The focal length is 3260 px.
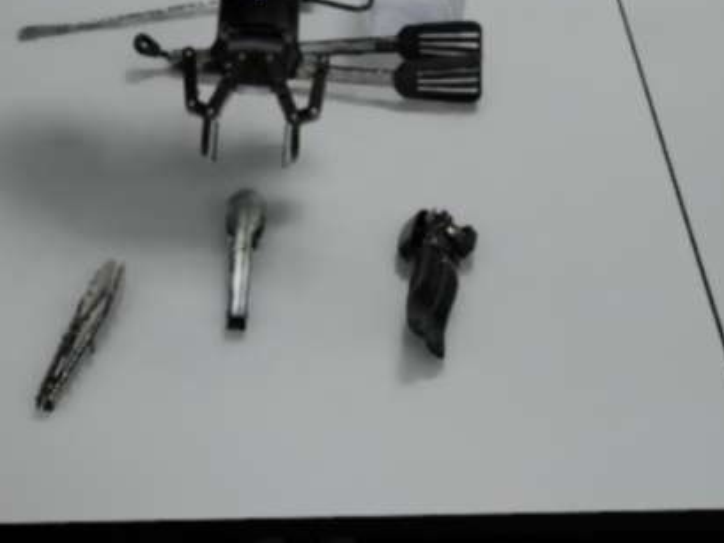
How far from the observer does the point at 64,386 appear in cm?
276.1

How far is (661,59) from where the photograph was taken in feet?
10.713

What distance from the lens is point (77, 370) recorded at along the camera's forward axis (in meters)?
2.783

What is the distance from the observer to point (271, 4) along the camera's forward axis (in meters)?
2.977

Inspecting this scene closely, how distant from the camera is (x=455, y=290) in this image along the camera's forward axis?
9.509ft

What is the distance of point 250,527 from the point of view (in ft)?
8.693

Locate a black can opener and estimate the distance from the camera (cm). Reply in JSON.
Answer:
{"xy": [427, 253], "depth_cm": 289.2}

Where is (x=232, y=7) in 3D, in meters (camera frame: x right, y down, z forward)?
(-0.118, -0.242, 2.983)

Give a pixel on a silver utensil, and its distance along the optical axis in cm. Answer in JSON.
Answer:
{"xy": [250, 206], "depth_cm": 296.6}

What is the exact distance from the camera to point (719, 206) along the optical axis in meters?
3.052

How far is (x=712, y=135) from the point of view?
315.3 centimetres

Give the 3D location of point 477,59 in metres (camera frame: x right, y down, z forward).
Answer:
(0.111, -0.205, 3.153)
